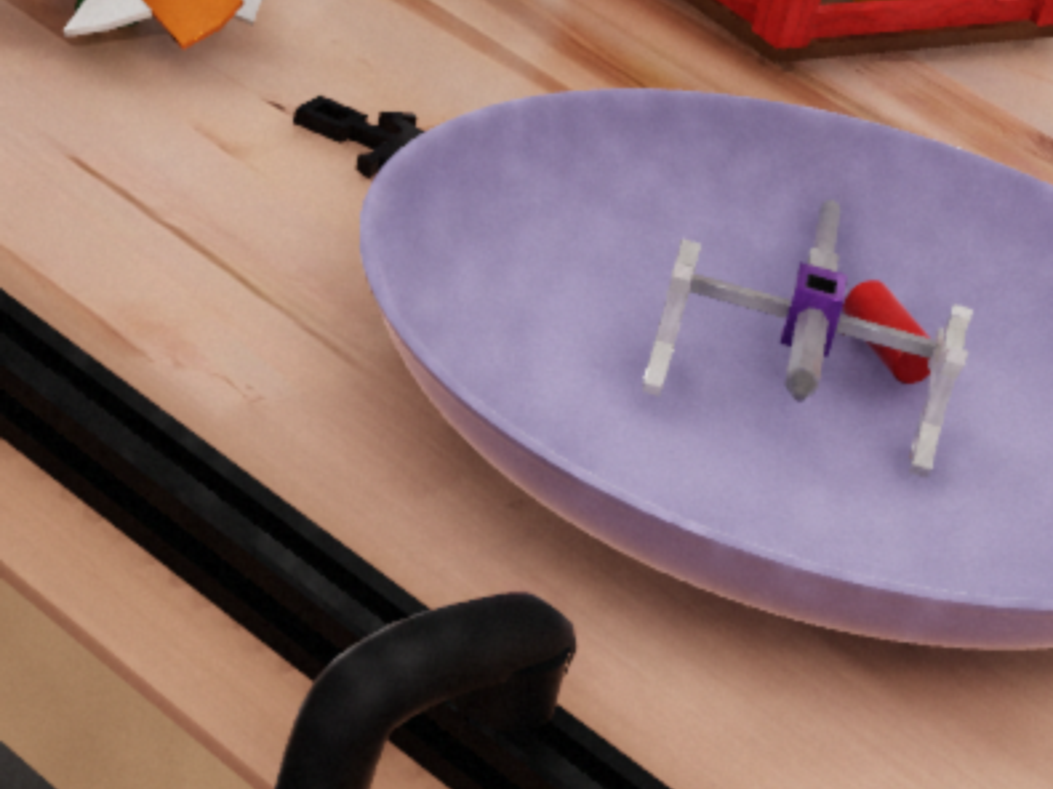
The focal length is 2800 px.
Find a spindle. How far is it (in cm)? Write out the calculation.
Location: (811, 326)
Edges: (671, 276), (964, 365)
Size in the image = sqrt((964 - 671)**2 + (365 - 276)**2) = 306 px
Physical size ~ 7.5 cm
Depth = focal length * physical size / size in the image = 2800 * 7.5 / 306 = 68.6 cm
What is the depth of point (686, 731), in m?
0.600
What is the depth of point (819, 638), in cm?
64.5
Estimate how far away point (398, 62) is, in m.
0.850
